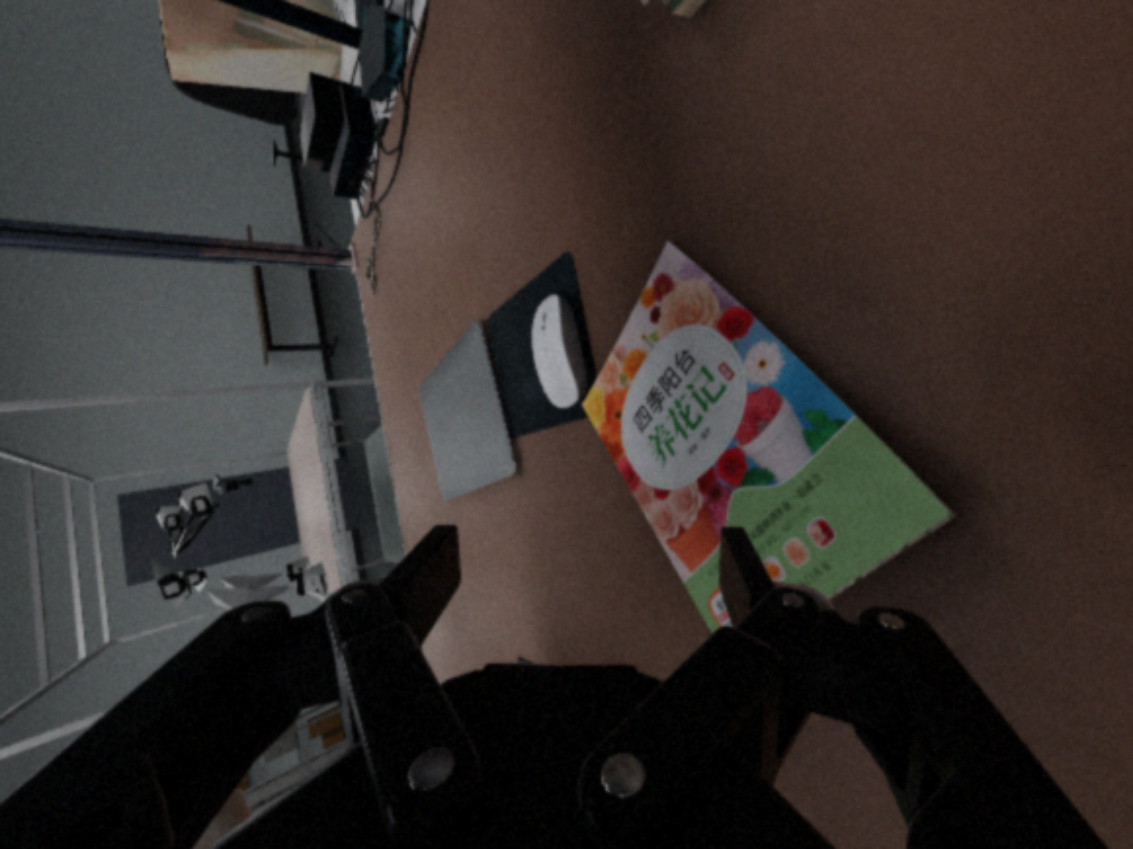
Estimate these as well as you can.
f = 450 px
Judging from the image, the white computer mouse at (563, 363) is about 4.3 inches long.
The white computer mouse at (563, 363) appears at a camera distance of 16.7 inches.
